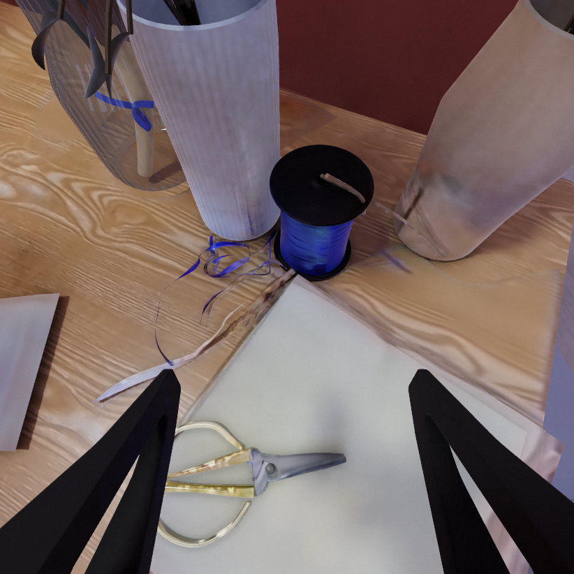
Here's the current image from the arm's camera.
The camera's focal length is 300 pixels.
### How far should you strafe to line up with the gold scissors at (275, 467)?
Left 12 mm

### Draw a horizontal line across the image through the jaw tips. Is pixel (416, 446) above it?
No

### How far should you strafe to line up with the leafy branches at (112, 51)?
Left 79 mm

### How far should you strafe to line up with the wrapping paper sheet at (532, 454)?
Right 211 mm

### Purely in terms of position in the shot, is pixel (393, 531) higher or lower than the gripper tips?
Lower

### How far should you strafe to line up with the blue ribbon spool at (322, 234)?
Right 28 mm

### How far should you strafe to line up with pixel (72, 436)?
Left 198 mm

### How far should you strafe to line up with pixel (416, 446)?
Right 111 mm

